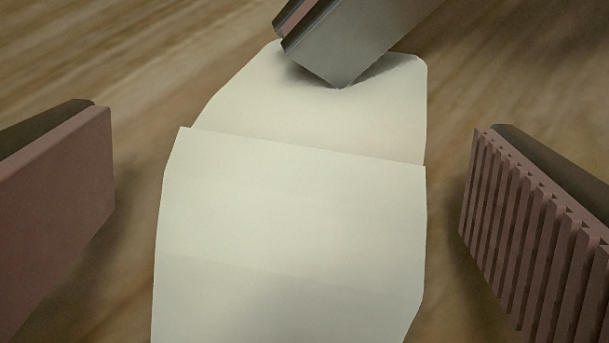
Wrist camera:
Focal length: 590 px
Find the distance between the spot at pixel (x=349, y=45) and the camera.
132 mm.
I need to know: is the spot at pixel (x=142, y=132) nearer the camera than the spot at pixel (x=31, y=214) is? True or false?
False.
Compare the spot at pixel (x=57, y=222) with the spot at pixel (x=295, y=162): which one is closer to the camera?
The spot at pixel (x=57, y=222).
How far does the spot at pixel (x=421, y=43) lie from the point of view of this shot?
163 mm.
